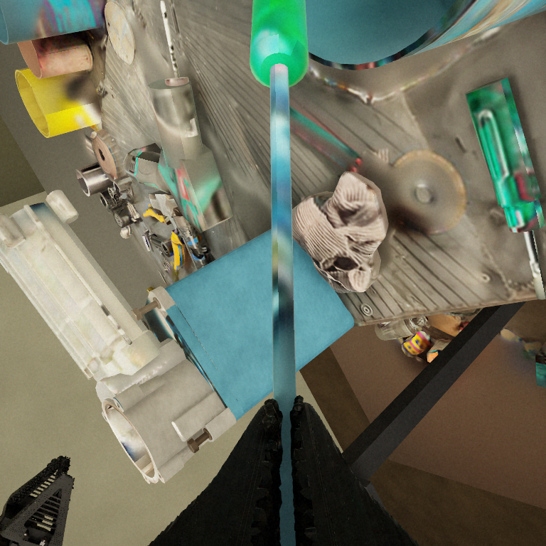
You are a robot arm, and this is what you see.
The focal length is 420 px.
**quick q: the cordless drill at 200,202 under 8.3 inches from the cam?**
No.

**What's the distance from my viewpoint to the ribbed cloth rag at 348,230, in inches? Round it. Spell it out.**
Thirteen inches.

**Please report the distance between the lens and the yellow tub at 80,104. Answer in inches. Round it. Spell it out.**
Twenty-six inches.

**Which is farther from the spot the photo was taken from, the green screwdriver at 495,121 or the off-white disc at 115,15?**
The off-white disc.

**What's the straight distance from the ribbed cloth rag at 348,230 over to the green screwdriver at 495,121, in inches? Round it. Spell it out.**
Five inches.

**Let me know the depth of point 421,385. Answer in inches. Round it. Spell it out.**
Thirty-two inches.

